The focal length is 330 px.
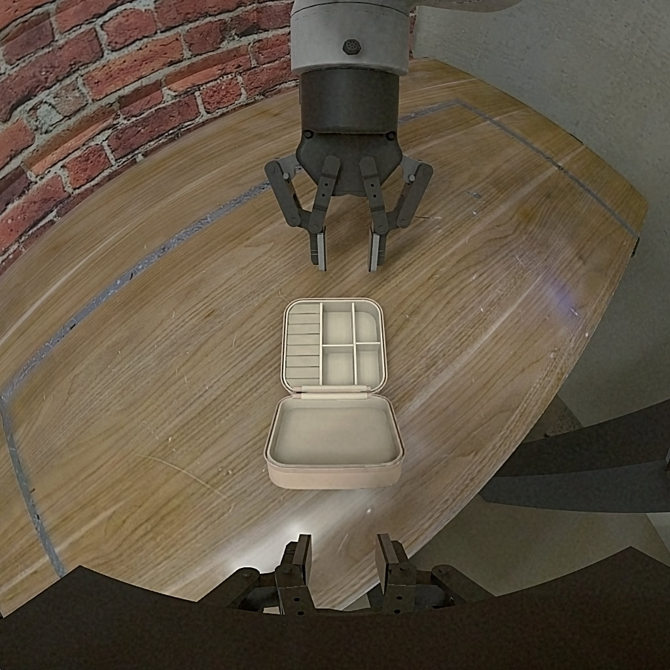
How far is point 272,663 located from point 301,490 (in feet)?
0.934

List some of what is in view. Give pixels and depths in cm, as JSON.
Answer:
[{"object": "pink jewelry box", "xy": [324, 372], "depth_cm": 32.7}]

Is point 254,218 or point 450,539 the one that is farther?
point 450,539

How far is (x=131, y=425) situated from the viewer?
0.303m

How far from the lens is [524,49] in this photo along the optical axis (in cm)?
49.3

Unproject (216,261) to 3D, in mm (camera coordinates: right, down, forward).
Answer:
(-148, -92, 386)

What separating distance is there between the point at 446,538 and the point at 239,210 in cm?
118.6

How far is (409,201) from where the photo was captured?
247mm

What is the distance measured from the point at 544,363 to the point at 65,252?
71.8 cm

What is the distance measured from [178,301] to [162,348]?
0.201 ft

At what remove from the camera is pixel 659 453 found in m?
0.292

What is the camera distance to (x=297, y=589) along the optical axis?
0.106m

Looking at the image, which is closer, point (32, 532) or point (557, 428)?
point (32, 532)

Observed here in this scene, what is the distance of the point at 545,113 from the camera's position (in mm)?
584

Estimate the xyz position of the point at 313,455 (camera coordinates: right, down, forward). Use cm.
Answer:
(-1.6, 8.8, 23.0)

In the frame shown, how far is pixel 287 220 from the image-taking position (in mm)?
260

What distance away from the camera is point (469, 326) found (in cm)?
35.1

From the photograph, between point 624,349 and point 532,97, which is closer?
point 532,97
